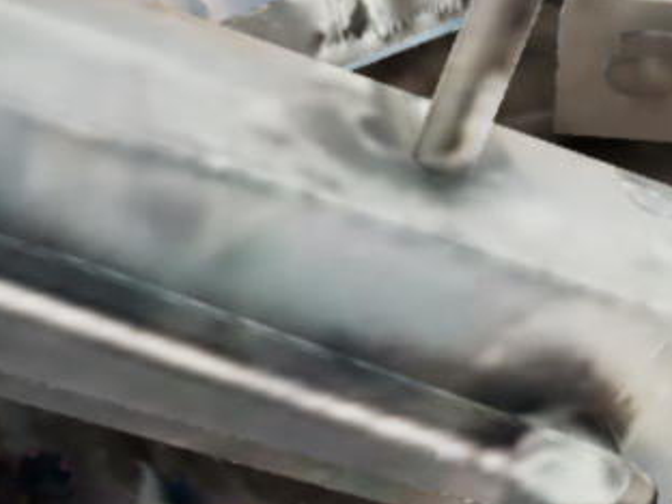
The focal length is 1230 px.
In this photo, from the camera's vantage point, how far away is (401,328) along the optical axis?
5.88 inches

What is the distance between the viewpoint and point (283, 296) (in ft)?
0.48

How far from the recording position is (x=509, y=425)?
0.14 m

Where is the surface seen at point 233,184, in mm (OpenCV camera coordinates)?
(-11, -8, 143)

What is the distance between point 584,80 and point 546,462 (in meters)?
0.09

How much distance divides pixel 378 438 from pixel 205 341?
2.2 cm

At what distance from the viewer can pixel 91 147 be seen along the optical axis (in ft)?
0.47

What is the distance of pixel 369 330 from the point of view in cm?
14.9

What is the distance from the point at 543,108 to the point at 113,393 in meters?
0.12

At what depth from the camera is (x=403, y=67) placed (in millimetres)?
243

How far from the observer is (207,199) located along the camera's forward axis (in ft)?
0.47

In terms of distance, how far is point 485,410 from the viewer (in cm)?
14.0

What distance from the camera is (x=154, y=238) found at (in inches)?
5.73

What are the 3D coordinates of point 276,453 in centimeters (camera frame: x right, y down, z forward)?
(-0.7, 2.5, 15.5)

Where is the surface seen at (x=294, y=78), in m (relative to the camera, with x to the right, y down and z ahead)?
(-0.005, -0.024, 0.171)
